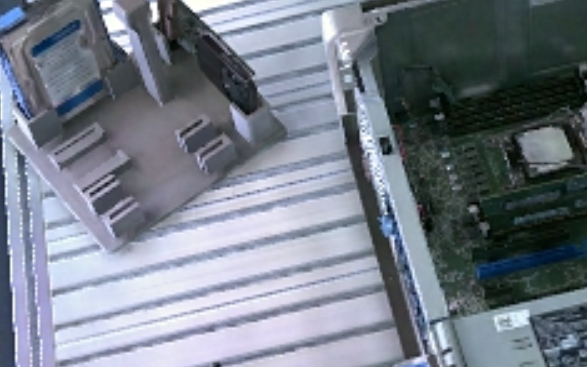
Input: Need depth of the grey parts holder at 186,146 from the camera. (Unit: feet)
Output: 4.5 ft
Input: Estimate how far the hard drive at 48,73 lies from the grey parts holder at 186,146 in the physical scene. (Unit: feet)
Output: 0.5 ft
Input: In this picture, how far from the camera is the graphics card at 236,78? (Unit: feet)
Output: 4.5 ft
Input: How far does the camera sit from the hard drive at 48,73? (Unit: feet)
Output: 4.5 ft
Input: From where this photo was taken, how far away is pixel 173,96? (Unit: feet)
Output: 4.7 ft
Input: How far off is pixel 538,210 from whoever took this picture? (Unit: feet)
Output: 4.1 ft
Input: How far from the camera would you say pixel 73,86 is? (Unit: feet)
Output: 4.6 ft
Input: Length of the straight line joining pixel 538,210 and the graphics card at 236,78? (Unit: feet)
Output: 1.1 ft
